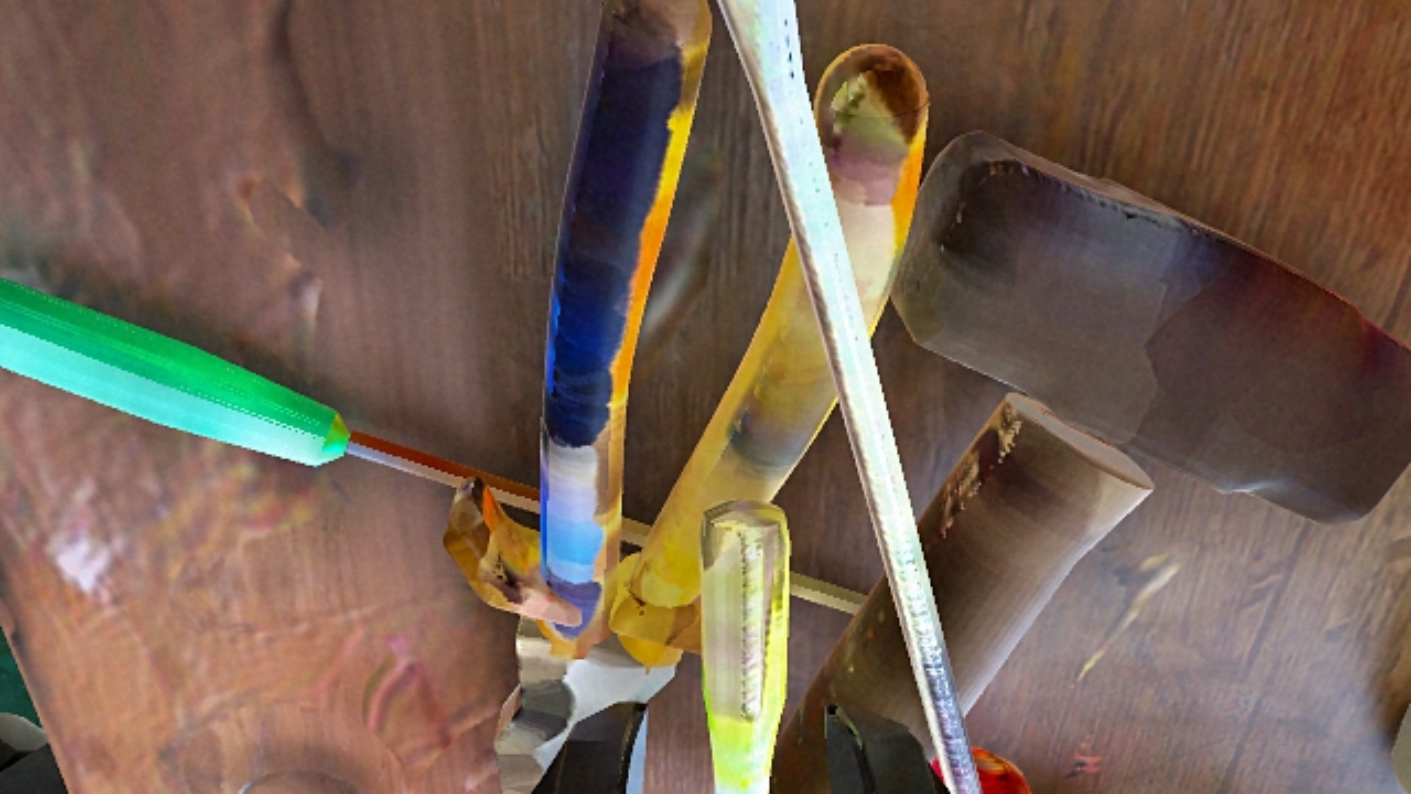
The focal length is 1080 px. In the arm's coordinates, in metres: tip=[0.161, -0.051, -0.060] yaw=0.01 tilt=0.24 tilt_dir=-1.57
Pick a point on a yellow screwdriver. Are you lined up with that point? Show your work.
Yellow screwdriver: pixel (748, 612)
Spot straight below the gripper: (726, 636)
Offset right in the image ≈ 0.004 m
Offset up in the image ≈ 0.005 m
Image right, in the arm's axes = (cos(yaw), sin(yaw)) = (cos(0.01), sin(0.01)) = (1.000, 0.010)
Image up, in the arm's axes = (-sin(yaw), cos(yaw)) = (-0.010, 1.000)
Move = offset right × image right + offset up × image up = 0.004 × (1.000, 0.010) + 0.005 × (-0.010, 1.000) = (0.004, 0.005) m
Target = tip + move = (0.161, -0.051) + (0.004, 0.005) = (0.165, -0.046) m
Distance to move = √(0.004² + 0.005²) = 0.006 m
Lined up (within 0.02 m)? 0.006 < 0.02, so yes
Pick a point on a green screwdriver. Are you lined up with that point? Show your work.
Green screwdriver: pixel (137, 382)
Spot straight below the gripper: (726, 636)
Offset right in the image ≈ -0.103 m
Offset up in the image ≈ 0.032 m
Image right, in the arm's axes = (cos(yaw), sin(yaw)) = (cos(0.01), sin(0.01)) = (1.000, 0.010)
Image up, in the arm's axes = (-sin(yaw), cos(yaw)) = (-0.010, 1.000)
Move = offset right × image right + offset up × image up = -0.103 × (1.000, 0.010) + 0.032 × (-0.010, 1.000) = (-0.103, 0.031) m
Target = tip + move = (0.161, -0.051) + (-0.103, 0.031) = (0.058, -0.020) m
Distance to move = √((-0.103)² + 0.031²) = 0.108 m
Lined up (within 0.02 m)? 0.108 ≥ 0.02, so no
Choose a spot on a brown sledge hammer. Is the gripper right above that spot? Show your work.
Brown sledge hammer: pixel (1041, 265)
Spot straight below the gripper: (726, 636)
Offset right in the image ≈ 0.045 m
Offset up in the image ≈ 0.064 m
Image right, in the arm's axes = (cos(yaw), sin(yaw)) = (cos(0.01), sin(0.01)) = (1.000, 0.010)
Image up, in the arm's axes = (-sin(yaw), cos(yaw)) = (-0.010, 1.000)
Move = offset right × image right + offset up × image up = 0.045 × (1.000, 0.010) + 0.064 × (-0.010, 1.000) = (0.044, 0.064) m
Target = tip + move = (0.161, -0.051) + (0.044, 0.064) = (0.205, 0.013) m
Distance to move = √(0.044² + 0.064²) = 0.078 m
Lined up (within 0.02 m)? 0.078 ≥ 0.02, so no
